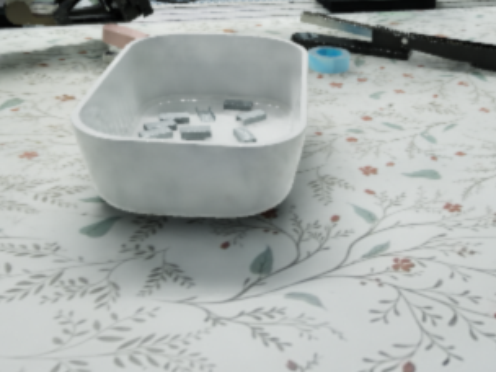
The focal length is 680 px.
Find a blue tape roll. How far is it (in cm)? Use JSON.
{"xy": [323, 64], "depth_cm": 76.8}
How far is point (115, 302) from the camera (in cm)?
39.7
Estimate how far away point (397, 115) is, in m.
0.675
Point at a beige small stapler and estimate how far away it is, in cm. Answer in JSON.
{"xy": [22, 5], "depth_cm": 75.8}
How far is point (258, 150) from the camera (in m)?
0.442
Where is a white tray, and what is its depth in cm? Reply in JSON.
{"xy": [178, 168], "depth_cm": 44.6}
